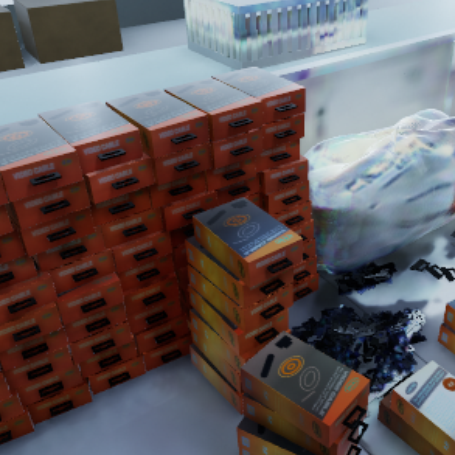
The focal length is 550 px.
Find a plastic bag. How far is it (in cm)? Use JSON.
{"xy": [353, 191], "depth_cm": 112.9}
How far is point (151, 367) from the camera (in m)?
1.031
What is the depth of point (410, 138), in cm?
124.7
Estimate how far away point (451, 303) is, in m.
1.052
